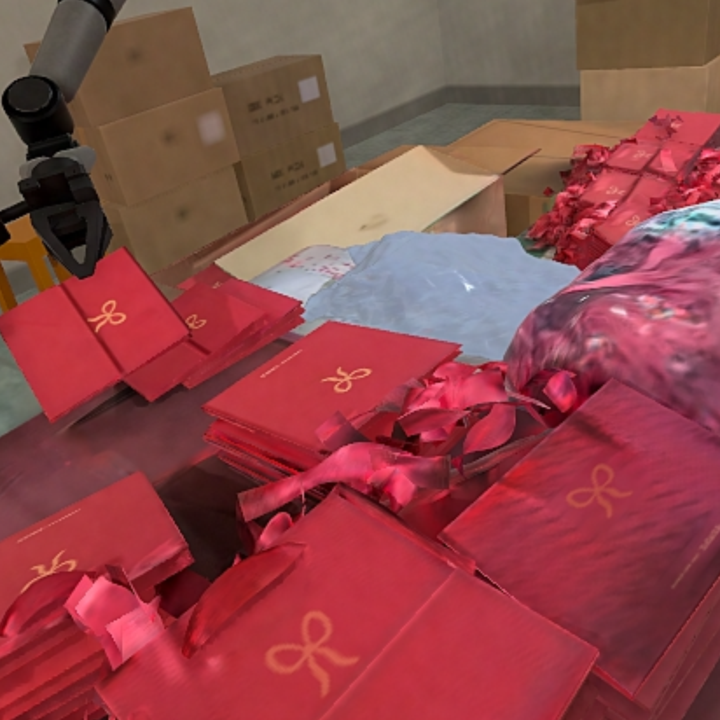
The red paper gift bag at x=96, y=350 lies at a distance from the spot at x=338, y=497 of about 34 centimeters.
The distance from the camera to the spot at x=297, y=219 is 109 centimeters.
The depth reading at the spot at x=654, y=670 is 28 centimeters.
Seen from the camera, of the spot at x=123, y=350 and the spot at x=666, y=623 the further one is the spot at x=123, y=350.
